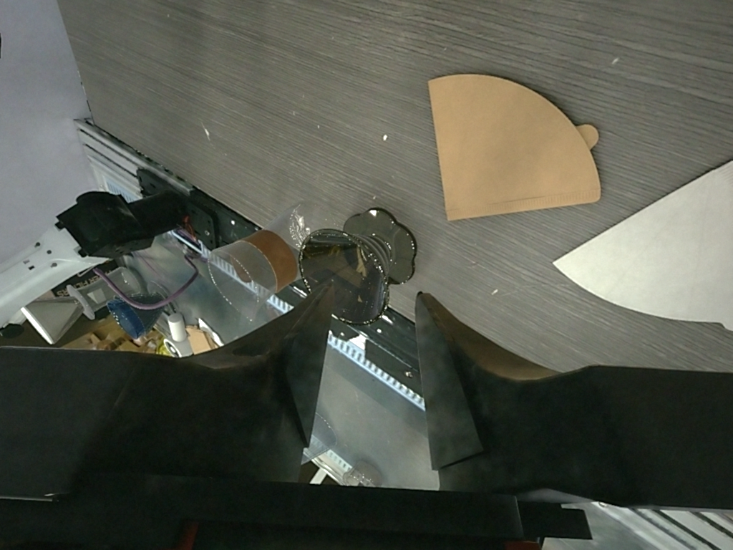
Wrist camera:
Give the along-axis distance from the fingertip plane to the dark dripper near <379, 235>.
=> The dark dripper near <379, 235>: 15.6 cm.
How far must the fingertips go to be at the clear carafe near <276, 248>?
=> Close to 20.7 cm.
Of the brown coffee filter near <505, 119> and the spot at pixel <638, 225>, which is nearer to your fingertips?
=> That's the brown coffee filter near <505, 119>.
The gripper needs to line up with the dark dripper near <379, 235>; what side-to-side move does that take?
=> Best guess: 0.3 cm to the right.
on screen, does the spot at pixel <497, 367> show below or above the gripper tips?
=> In the photo, the spot at pixel <497, 367> is below the gripper tips.
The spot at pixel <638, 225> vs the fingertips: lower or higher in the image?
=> The spot at pixel <638, 225> is higher in the image.
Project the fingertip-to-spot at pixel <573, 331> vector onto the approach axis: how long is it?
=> I'd say 5.9 cm.
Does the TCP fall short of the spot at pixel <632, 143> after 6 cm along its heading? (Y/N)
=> Y
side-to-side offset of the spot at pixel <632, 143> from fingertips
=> Maybe 17.1 cm to the right.
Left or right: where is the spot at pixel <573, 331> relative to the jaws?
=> Right, no doubt.
